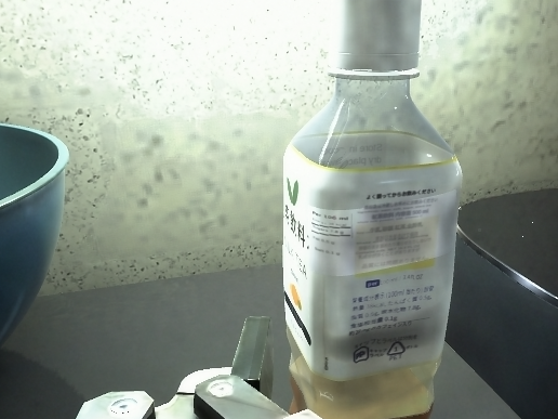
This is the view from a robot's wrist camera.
**The surface at x=69, y=133 is less than 20 cm from camera, true?
1: Yes 2: No**
2

**The bottle at x=375, y=241 is less than 10 cm from camera, true?
1: No 2: Yes**
1

**The surface at x=17, y=43 is less than 60 cm from camera, true?
1: Yes 2: No**
1

**The surface at x=246, y=388 is less than 5.2 cm from camera, true?
1: No 2: Yes**
1

**The surface at x=18, y=266 is less than 60 cm from camera, true?
1: Yes 2: No**
1

**The surface at x=120, y=211 is less than 81 cm from camera, true?
1: No 2: Yes**
2

